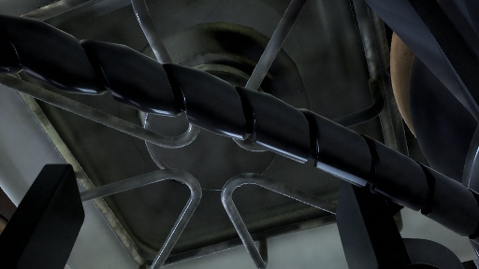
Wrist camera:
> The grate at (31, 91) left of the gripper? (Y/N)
Y
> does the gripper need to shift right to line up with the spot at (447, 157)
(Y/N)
Y
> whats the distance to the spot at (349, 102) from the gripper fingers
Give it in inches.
7.5
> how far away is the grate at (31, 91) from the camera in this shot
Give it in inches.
9.4
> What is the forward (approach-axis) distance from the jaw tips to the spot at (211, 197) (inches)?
6.3
